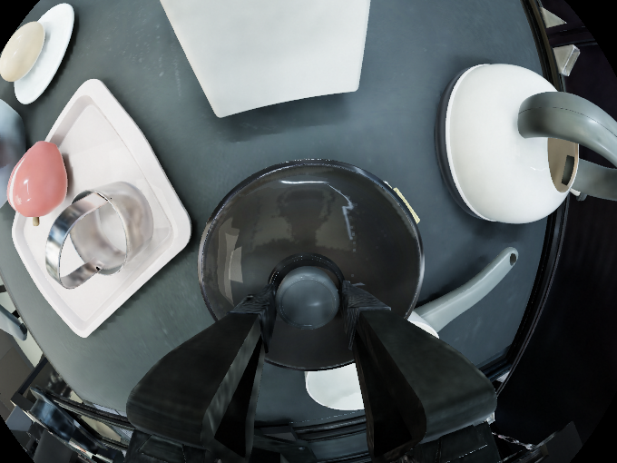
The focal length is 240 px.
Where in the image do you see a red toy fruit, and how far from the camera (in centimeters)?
(49,186), 9.4 centimeters

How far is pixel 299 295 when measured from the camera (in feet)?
0.314

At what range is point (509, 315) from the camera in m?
0.217

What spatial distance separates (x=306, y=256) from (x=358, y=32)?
99 millimetres

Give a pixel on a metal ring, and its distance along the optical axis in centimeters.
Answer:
[135,209], 12.2 centimeters

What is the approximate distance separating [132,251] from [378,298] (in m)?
0.143

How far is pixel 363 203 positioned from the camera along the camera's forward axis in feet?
0.345

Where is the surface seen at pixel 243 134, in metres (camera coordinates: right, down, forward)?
(-0.039, -0.058, 0.135)

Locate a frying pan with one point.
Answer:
(470,294)

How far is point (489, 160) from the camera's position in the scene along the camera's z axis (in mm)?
107

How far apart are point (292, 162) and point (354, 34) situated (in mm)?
64

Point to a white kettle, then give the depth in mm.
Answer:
[533,148], 85 mm

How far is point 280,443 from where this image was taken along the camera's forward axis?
0.210 m

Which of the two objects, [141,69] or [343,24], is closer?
[343,24]

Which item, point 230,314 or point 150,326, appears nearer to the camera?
point 230,314

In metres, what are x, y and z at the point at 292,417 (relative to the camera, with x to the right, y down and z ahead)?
(-0.018, 0.224, 0.233)

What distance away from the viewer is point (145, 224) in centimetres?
13.1

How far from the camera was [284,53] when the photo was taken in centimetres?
8.0

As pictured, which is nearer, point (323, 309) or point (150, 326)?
point (323, 309)

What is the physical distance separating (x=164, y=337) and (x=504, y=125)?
295 millimetres

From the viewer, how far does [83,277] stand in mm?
100
